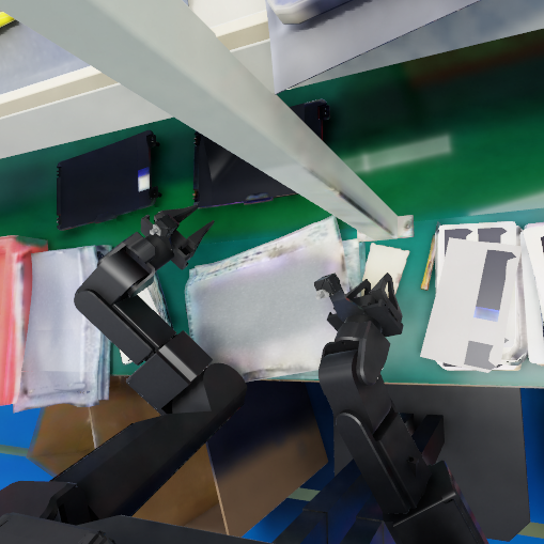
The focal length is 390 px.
Next, the distance between point (253, 143) and point (75, 241). I need it in centimeters. Answer in JSON. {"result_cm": 97.8}
Next, the distance between point (108, 298) and point (280, 193). I need it in centimeters. Answer in JSON. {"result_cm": 36.5}
Next, the distance between point (43, 269) and point (248, 464). I need it in centimeters. Answer in JSON. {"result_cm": 77.4}
Would you say point (75, 241) or point (173, 67) is farther from the camera? Answer in JSON. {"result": "point (75, 241)"}
Tell me which of point (43, 269) and point (108, 298) is more distant from the lens. Answer in JSON. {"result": "point (43, 269)"}
I want to know how far point (248, 464) is from the camera. I need it in centimeters. Answer in JSON. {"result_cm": 121.2}
Which one is more in the foreground, point (253, 143) or point (280, 193)? Answer in JSON. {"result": "point (253, 143)"}
